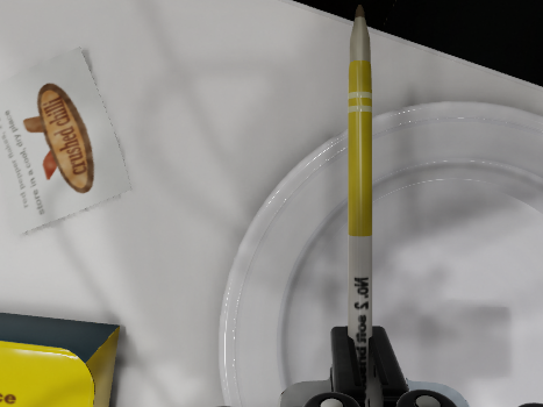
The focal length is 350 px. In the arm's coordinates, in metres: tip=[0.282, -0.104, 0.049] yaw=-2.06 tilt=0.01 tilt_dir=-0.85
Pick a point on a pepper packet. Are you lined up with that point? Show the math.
Pepper packet: pixel (72, 136)
Spot straight below the gripper: (349, 314)
Error right in the image ≈ -0.116 m
Error up in the image ≈ 0.074 m
Image right, in the arm's axes = (cos(yaw), sin(yaw)) = (cos(-2.06), sin(-2.06)) = (-0.470, -0.883)
Image up, in the arm's axes = (-sin(yaw), cos(yaw)) = (0.883, -0.470)
Move = error right × image right + error up × image up = -0.116 × (-0.470, -0.883) + 0.074 × (0.883, -0.470) = (0.120, 0.068) m
Goal = tip + move = (0.282, -0.104) + (0.120, 0.068) = (0.402, -0.036) m
Length of the move = √(0.120² + 0.068²) = 0.138 m
Lined up (within 0.02 m)? 0.138 ≥ 0.02, so no
